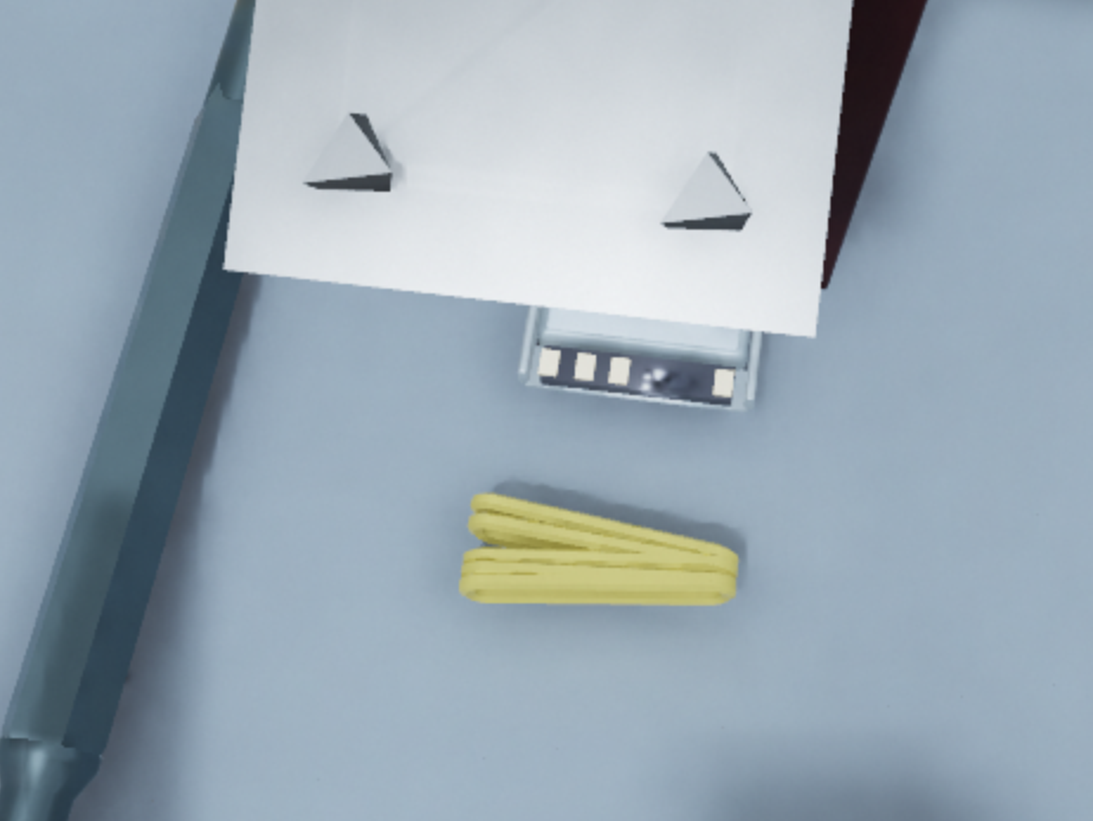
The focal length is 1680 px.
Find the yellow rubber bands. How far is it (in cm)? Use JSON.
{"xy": [639, 557], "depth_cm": 15.6}
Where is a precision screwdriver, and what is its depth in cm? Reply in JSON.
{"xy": [117, 516], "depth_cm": 15.6}
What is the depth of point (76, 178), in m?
0.18
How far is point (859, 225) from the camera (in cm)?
18.0
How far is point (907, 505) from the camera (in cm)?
16.6
